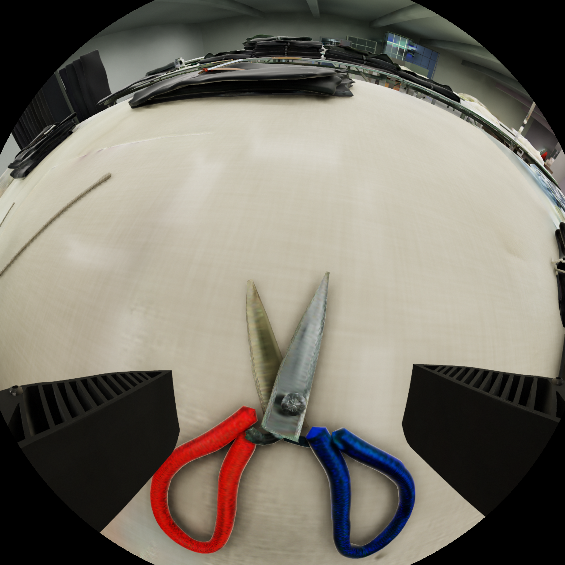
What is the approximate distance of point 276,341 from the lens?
0.115m

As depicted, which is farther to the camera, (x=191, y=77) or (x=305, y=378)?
(x=191, y=77)

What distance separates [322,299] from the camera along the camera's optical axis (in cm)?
11.7

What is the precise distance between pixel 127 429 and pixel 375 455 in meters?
0.105

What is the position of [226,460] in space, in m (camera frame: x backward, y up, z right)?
(-0.077, -0.088, -0.028)

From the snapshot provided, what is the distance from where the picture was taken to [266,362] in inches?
4.32

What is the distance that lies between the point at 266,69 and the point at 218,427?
59.3 centimetres

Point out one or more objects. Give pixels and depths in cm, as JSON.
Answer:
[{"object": "cord", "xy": [101, 180], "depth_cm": 19.7}, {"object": "folded dark garment", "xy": [285, 69], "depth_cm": 30.1}]

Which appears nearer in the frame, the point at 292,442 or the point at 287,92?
the point at 292,442

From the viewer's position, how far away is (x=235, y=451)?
79 mm

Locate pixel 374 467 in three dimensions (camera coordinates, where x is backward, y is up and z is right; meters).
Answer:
(-0.072, -0.093, 0.046)

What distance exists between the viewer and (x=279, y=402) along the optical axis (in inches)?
3.64

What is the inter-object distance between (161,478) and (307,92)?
1.815 feet

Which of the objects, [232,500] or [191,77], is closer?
[232,500]

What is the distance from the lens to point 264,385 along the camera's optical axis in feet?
0.341

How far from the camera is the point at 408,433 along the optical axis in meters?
0.048

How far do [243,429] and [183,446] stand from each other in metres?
0.035

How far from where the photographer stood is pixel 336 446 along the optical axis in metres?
0.080
